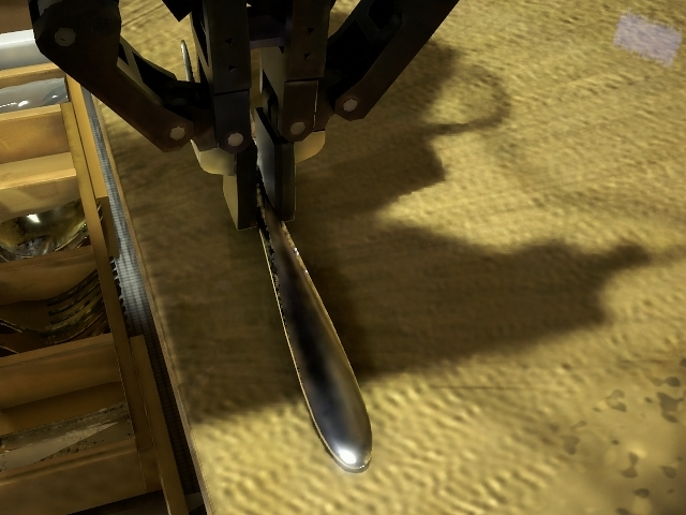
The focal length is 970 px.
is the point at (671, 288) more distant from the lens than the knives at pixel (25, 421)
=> No
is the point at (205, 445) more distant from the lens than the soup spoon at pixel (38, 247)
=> No
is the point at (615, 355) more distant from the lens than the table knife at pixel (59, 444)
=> No
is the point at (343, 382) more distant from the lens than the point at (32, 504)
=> No
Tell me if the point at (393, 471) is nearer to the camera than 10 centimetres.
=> No
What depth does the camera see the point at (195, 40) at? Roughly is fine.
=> About 31 centimetres
